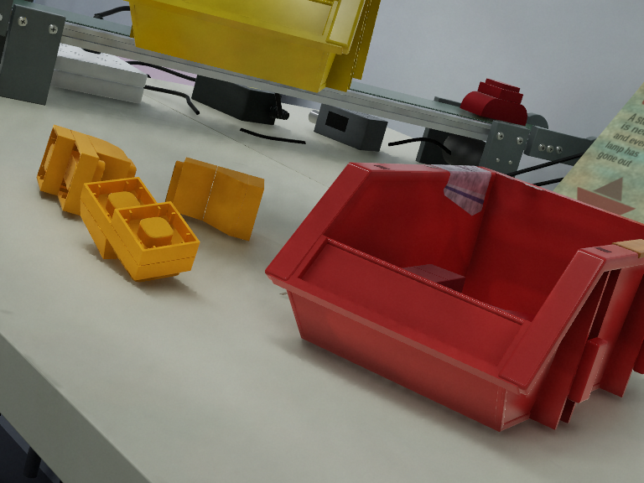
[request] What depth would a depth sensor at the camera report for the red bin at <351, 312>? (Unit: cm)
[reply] 47.1 centimetres.
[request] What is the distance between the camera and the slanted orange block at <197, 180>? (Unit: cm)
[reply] 66.3 centimetres.
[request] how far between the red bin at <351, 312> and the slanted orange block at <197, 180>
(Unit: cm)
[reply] 21.7 centimetres.
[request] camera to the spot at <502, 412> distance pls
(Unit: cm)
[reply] 45.6 centimetres.
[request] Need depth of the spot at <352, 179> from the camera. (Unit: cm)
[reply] 51.2 centimetres.
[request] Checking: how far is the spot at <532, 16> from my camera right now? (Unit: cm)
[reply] 129.8 centimetres.
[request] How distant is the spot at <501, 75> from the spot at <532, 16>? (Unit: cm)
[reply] 7.2 centimetres.
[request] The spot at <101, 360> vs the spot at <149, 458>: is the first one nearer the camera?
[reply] Nope.
